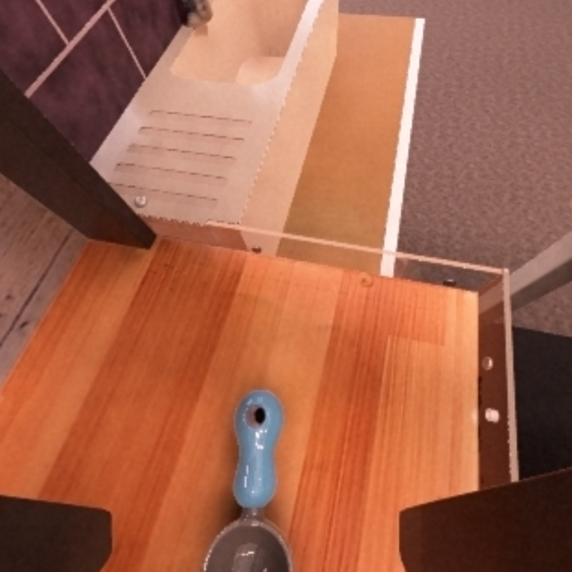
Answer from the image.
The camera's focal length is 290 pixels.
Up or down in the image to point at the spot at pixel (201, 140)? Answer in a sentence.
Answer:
Seen from the hand camera, aiming at the spot at pixel (201, 140) calls for a shift up.
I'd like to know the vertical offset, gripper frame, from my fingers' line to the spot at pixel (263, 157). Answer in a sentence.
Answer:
To bring the jaws onto the spot at pixel (263, 157) vertically in the wrist view, the gripper should travel 147 millimetres up.
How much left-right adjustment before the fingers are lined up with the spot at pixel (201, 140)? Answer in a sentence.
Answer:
In the left-right direction, the spot at pixel (201, 140) is displaced from the claw by 60 millimetres to the left.
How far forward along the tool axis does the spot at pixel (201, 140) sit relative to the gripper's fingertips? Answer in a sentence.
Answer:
The approach-axis offset between the TCP and the spot at pixel (201, 140) is 133 millimetres.
